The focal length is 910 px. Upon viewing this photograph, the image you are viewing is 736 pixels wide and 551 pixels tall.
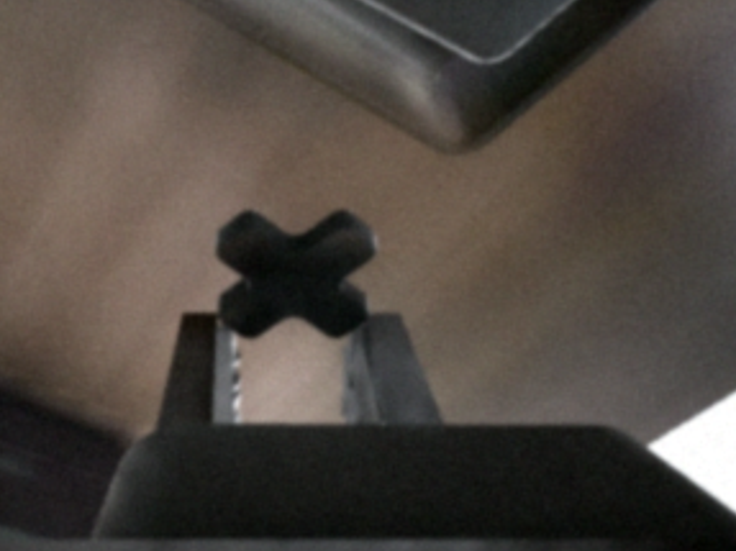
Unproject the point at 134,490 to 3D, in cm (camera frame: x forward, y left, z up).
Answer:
(3.2, 0.9, -0.8)

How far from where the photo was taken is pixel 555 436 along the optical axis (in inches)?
1.58

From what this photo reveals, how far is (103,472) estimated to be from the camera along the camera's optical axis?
0.184 metres

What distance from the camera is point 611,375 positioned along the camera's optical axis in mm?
206

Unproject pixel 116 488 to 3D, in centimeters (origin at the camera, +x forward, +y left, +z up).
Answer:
(3.4, 1.0, -0.8)

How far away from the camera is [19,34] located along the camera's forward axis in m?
0.121

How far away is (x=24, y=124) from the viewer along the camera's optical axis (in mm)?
133

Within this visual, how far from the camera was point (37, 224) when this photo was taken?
0.149 m

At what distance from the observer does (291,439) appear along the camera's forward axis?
38mm

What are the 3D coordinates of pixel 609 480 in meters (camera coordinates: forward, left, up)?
(0.035, -0.008, -0.007)

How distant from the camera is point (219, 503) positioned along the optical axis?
0.031 meters

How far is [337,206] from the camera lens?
15.6 cm
